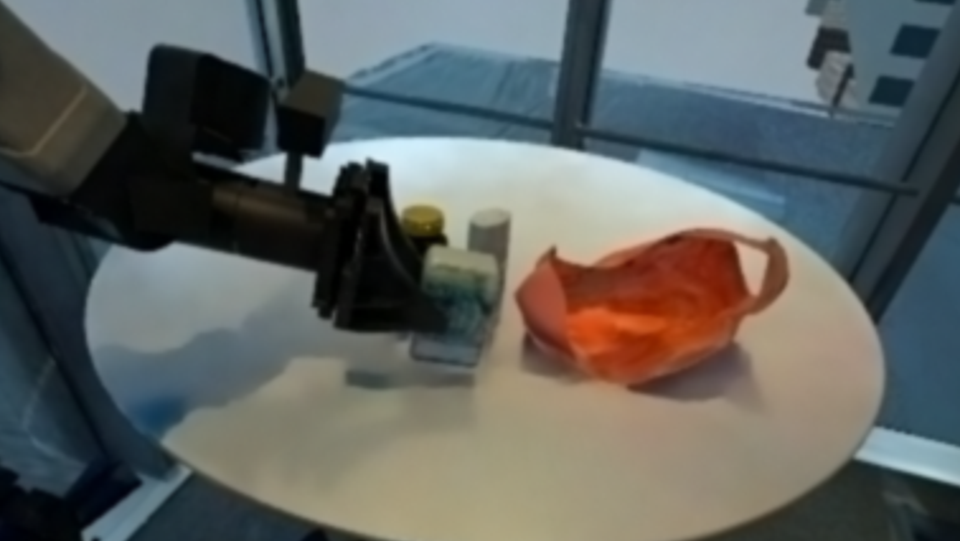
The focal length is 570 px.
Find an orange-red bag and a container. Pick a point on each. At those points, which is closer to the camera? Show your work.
Orange-red bag: pixel (603, 323), depth ≈ 61.0 cm
Container: pixel (455, 273), depth ≈ 42.8 cm
Compare the depths: 42.8 < 61.0
Answer: container
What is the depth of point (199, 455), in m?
0.414
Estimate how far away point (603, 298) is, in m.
0.652
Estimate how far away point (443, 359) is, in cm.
47.2
